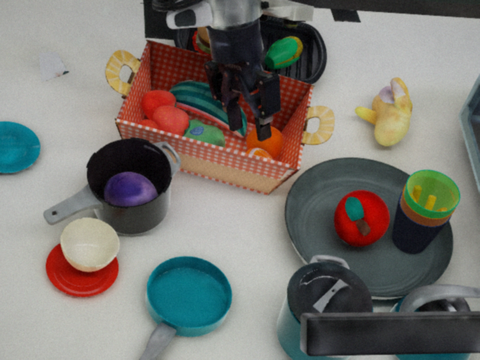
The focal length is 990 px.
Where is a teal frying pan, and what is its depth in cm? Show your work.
Pixel: (205, 304)
Endpoints: (146, 306), (226, 314)
Apparent span = √((226 − 146)² + (314 − 306)²) = 80 px
True span ≈ 11.0 cm
Distance = focal length × true span ÷ apparent span = 990 × 11.0 ÷ 80 = 136.1 cm
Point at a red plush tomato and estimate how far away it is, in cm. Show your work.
Pixel: (358, 220)
Endpoints: (348, 244), (374, 193)
Apparent span = √((374 − 348)² + (244 − 193)²) = 57 px
True span ≈ 8.0 cm
Distance = focal length × true span ÷ apparent span = 990 × 8.0 ÷ 57 = 138.9 cm
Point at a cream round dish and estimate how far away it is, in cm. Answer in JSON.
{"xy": [92, 250], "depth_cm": 134.2}
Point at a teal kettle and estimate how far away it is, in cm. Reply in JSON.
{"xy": [434, 291], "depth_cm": 125.8}
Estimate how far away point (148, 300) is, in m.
1.28
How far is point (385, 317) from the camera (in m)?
0.86
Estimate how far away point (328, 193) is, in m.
1.49
